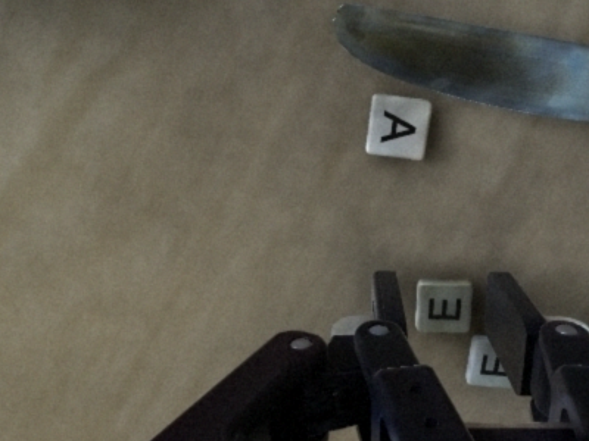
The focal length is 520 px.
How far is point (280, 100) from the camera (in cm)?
16.5
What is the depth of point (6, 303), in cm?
18.5
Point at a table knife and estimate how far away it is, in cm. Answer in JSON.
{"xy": [555, 84], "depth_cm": 16.0}
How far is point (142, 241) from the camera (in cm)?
17.8
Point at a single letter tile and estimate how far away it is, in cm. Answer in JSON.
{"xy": [405, 116], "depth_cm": 16.1}
